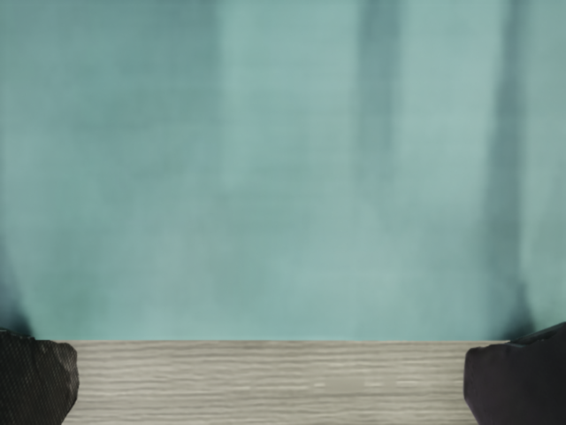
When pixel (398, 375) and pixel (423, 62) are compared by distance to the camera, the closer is pixel (423, 62).
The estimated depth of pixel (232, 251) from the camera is 7.7 centimeters.
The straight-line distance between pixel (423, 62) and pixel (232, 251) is 4.7 centimeters.
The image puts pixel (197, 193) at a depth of 7.4 centimeters.
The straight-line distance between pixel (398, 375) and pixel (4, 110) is 12.2 centimeters.
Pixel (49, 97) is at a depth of 6.9 centimeters.
